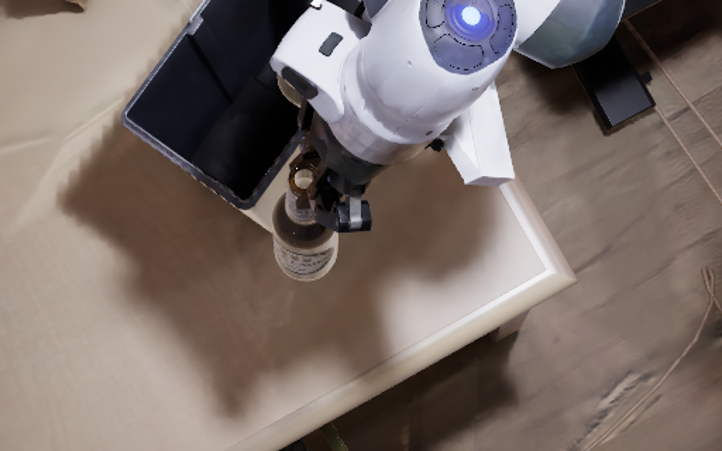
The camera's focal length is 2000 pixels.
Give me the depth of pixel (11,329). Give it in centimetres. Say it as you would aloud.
Two hundred fifteen centimetres

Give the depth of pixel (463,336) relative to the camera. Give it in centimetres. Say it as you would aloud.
Two hundred thirteen centimetres

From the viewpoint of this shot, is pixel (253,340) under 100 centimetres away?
No

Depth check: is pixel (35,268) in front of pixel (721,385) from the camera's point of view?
Yes

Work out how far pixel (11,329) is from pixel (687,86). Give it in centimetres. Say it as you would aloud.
One hundred twenty centimetres

